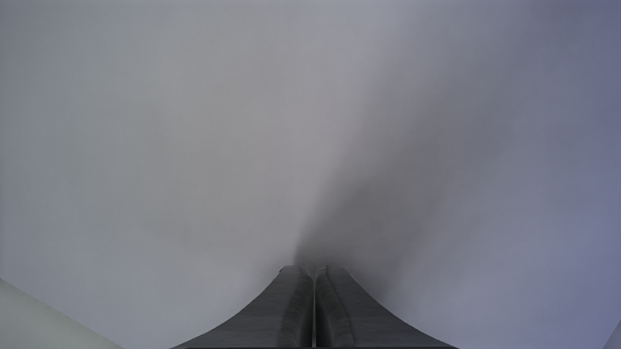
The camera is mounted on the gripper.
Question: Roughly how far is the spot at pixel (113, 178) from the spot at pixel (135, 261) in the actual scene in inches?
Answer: 0.7 in

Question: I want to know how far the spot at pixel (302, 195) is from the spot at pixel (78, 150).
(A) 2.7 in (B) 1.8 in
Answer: (B) 1.8 in

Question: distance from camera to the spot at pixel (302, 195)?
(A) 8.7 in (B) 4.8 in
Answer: (B) 4.8 in

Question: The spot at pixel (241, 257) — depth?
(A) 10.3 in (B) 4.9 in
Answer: (B) 4.9 in

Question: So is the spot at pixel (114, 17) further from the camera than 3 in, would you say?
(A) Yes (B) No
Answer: (A) Yes

